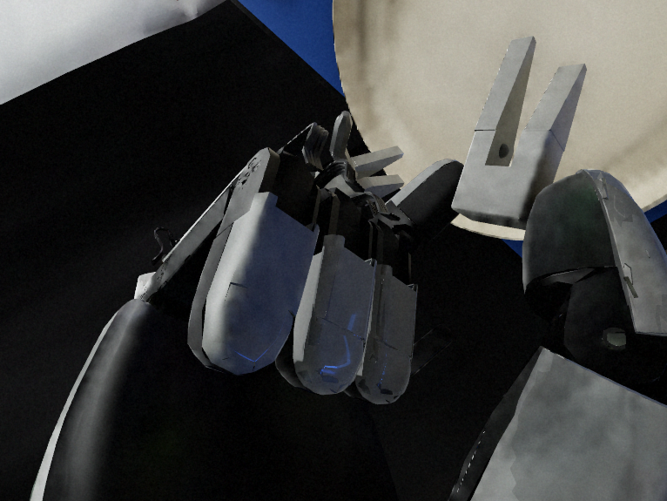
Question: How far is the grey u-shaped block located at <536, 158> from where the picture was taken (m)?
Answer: 0.104 metres

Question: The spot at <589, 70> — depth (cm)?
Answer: 15.5 centimetres

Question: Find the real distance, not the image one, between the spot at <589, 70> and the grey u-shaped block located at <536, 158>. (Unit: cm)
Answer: 8.7 centimetres

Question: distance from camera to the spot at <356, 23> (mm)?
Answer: 222 millimetres

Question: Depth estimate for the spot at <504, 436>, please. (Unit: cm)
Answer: 6.9 centimetres

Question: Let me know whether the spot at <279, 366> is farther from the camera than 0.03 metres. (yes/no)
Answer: yes

